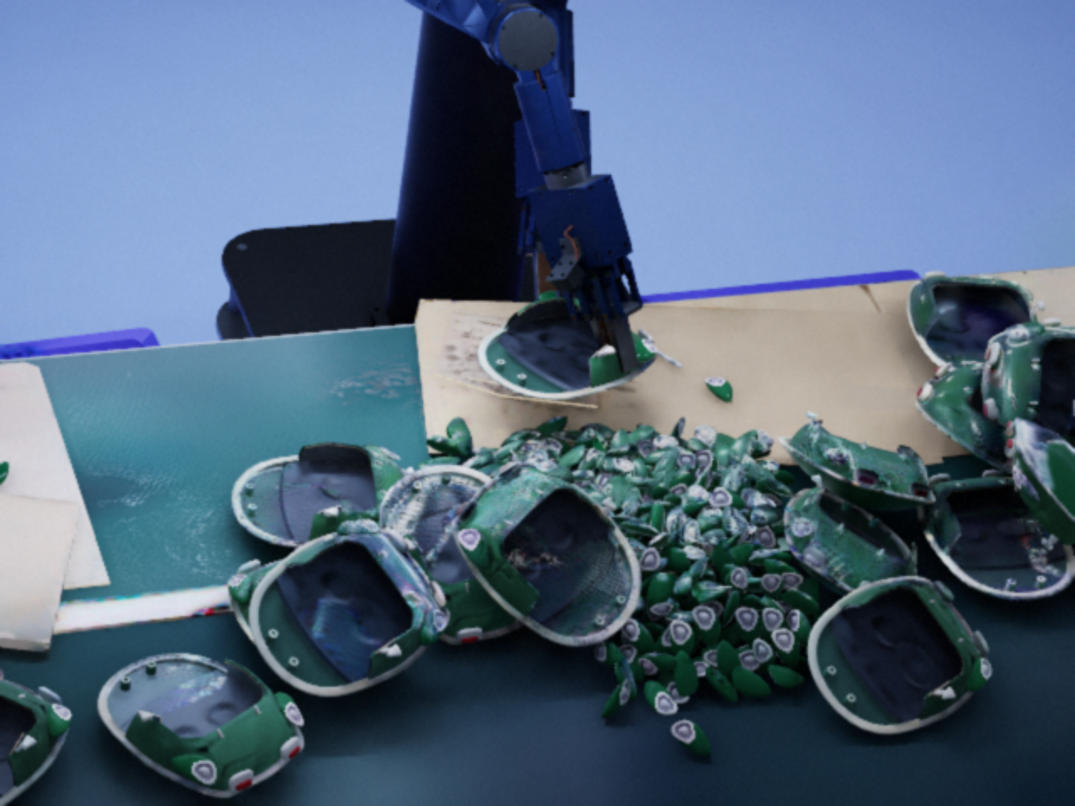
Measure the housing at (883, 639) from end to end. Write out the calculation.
Physical size ~ 14.3 cm
Edges: (850, 593), (940, 718)
Size in pixels = sqrt((940 - 850)**2 + (718 - 593)**2) = 154 px
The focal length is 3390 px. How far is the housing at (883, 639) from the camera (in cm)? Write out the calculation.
Depth = focal length * physical size / size in pixels = 3390 * 14.3 / 154 = 314.8 cm
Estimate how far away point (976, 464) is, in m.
3.447
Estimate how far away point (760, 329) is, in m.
3.581
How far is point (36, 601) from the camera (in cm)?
306.9
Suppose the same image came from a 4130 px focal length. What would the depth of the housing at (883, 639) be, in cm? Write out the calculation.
Depth = focal length * physical size / size in pixels = 4130 * 14.3 / 154 = 383.5 cm
